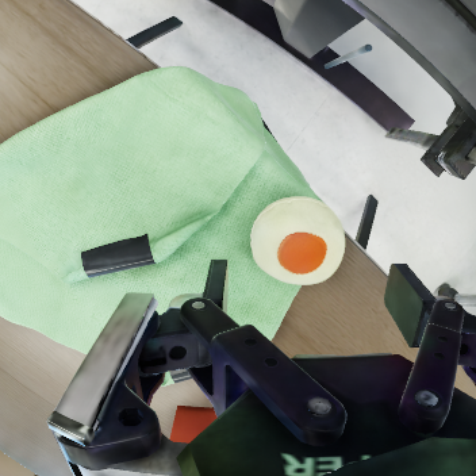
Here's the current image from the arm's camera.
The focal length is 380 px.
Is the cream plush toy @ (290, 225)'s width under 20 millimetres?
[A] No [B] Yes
[A]
